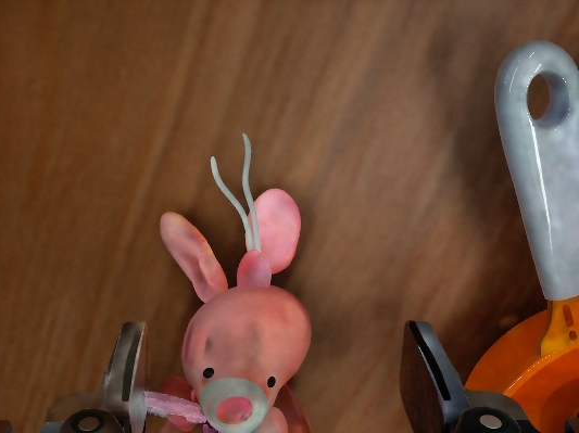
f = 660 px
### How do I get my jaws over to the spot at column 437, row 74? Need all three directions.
The fingertips need to go 1.6 inches right, 2.9 inches up and 0.4 inches forward.

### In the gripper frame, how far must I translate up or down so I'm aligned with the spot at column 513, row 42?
3.2 inches up.

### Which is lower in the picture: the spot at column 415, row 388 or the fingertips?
In the picture, the spot at column 415, row 388 appears lower than the fingertips.

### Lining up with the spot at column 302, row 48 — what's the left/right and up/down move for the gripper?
Correction is 0.2 inches right and 3.2 inches up.

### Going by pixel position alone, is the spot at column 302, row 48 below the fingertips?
No.

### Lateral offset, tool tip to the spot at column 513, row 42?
Roughly 2.3 inches right.

